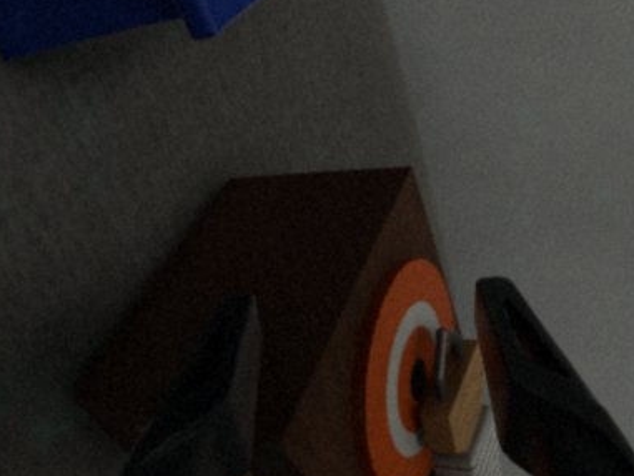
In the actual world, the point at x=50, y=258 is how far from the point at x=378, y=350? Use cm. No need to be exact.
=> 8 cm
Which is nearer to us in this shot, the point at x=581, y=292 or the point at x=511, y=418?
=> The point at x=511, y=418
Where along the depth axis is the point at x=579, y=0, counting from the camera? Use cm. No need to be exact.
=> 51 cm
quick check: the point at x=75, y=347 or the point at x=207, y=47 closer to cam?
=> The point at x=75, y=347
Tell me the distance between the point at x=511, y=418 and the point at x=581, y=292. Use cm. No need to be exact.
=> 69 cm
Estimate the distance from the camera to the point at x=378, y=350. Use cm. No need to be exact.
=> 13 cm
